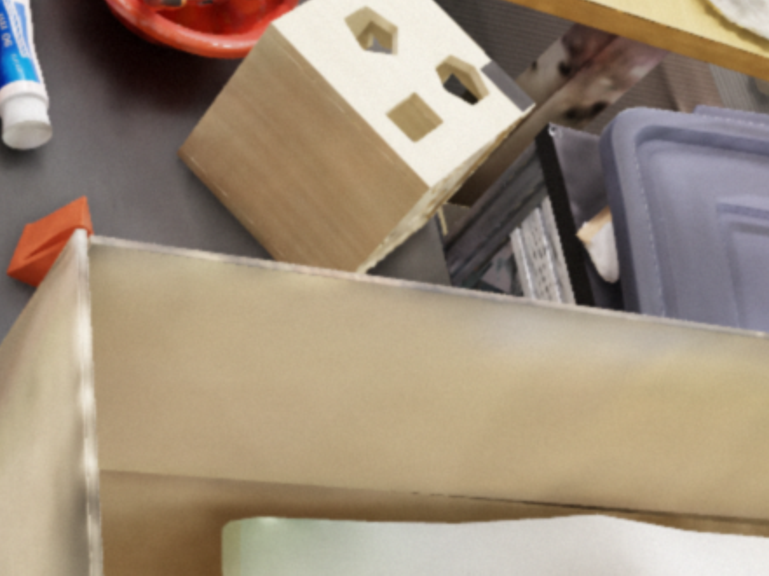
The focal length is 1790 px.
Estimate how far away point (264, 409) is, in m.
0.683
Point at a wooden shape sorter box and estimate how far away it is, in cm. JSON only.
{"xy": [333, 157], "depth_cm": 111.8}
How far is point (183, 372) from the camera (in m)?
0.651
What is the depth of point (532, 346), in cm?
69.5
